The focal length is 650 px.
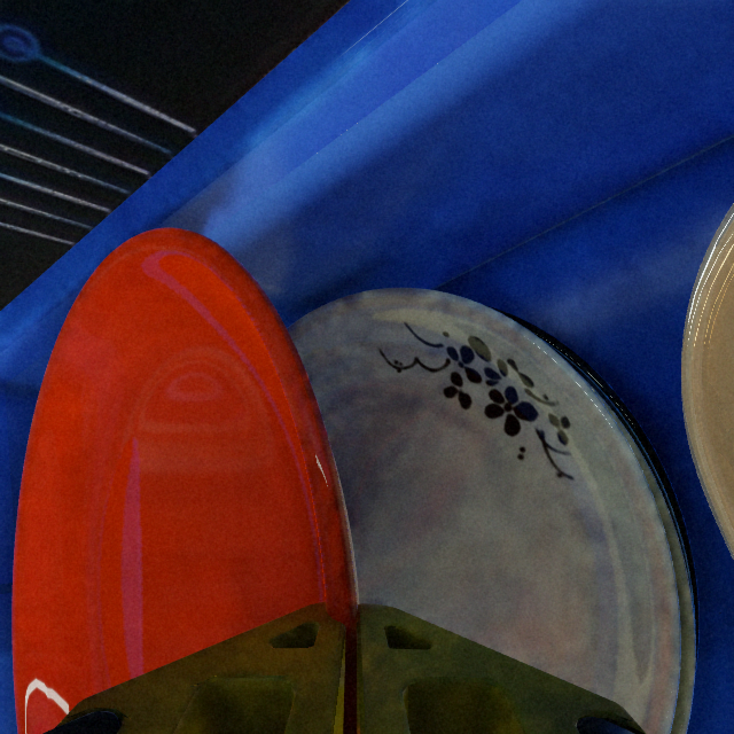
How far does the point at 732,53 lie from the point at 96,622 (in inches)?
7.97

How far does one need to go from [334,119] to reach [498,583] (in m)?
0.116

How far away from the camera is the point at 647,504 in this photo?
0.128 metres

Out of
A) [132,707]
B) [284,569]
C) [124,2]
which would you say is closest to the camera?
[132,707]

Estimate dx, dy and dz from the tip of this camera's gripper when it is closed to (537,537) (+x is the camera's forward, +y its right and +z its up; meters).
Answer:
(0.065, 0.044, -0.004)

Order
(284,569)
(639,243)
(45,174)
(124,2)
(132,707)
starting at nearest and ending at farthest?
(132,707), (284,569), (639,243), (124,2), (45,174)

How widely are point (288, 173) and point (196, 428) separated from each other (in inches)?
2.32

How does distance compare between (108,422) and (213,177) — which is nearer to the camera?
(213,177)

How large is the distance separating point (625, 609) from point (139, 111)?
0.879ft

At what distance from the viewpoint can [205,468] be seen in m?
0.139

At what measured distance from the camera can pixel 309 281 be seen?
0.609ft

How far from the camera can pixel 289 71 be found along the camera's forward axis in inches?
4.73

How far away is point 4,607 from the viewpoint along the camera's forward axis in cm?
18.9

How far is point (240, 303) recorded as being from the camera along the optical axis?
0.104 meters

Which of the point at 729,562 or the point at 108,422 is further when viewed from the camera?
the point at 108,422

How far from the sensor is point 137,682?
0.065m

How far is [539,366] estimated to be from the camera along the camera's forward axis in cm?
14.6

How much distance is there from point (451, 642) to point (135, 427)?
11.9cm

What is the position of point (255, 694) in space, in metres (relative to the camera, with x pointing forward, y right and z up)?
(0.067, -0.012, -0.034)

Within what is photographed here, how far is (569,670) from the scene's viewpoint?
14.9 cm

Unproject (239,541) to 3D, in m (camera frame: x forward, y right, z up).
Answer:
(0.126, -0.025, -0.034)

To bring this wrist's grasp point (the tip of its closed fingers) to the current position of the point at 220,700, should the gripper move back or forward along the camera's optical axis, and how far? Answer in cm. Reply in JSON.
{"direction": "back", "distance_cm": 2.5}

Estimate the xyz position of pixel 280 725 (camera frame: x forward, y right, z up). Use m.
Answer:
(0.069, -0.009, -0.038)

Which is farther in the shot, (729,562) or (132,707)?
(729,562)

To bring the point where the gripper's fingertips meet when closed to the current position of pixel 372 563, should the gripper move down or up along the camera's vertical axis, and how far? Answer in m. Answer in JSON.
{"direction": "down", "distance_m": 0.019}

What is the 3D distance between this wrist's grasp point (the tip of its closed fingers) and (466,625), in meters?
0.085

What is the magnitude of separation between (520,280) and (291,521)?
0.108m
